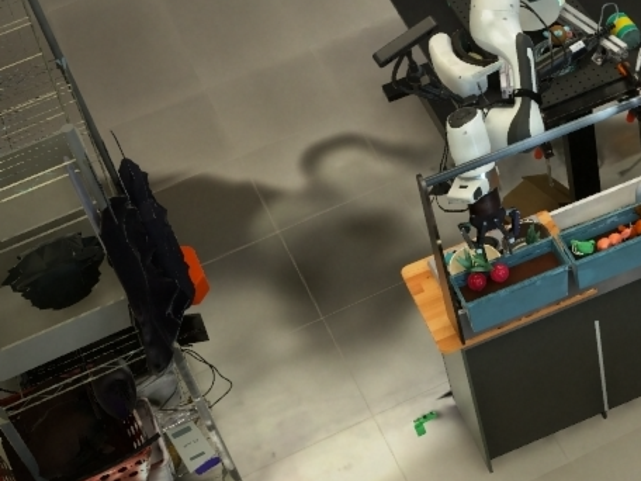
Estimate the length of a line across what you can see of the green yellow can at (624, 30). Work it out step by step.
True span ~ 10.0 cm
Edges: (611, 16), (637, 44)
Span in the image = sqrt((637 - 611)**2 + (44 - 16)**2) = 38 px
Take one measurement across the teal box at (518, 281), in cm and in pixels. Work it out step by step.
True span ~ 26.4 cm
Edges: (461, 304), (569, 261)
Span in the image = sqrt((569 - 461)**2 + (304 - 261)**2) = 116 px
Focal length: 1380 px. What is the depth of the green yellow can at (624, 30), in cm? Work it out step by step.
Depth = focal length * true span / span in the image = 1380 * 10.0 / 38 = 363.2 cm
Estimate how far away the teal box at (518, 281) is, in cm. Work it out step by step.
Depth = focal length * true span / span in the image = 1380 * 26.4 / 116 = 314.1 cm
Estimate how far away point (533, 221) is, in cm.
329.7
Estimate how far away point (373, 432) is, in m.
3.752
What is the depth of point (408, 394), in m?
3.823
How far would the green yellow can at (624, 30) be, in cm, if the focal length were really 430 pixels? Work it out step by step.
Depth = focal length * true span / span in the image = 430 * 10.0 / 38 = 113.2 cm
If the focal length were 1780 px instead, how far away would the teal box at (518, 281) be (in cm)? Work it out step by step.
Depth = focal length * true span / span in the image = 1780 * 26.4 / 116 = 405.1 cm
